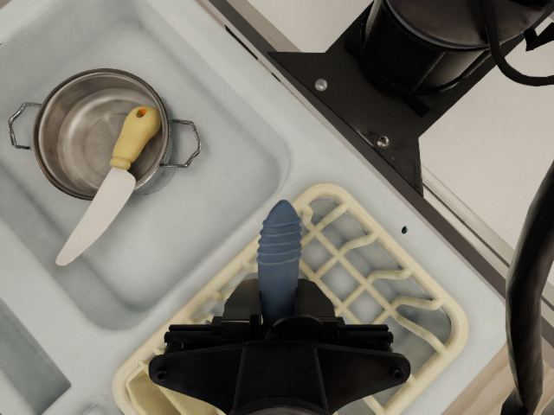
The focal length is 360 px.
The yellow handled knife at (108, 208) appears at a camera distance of 24.9 cm.
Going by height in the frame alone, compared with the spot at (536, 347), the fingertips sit higher.
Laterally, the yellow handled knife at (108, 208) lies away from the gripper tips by 11.7 cm to the left.
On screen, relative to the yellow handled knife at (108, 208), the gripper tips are lower.
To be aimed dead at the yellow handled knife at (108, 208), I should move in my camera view up.
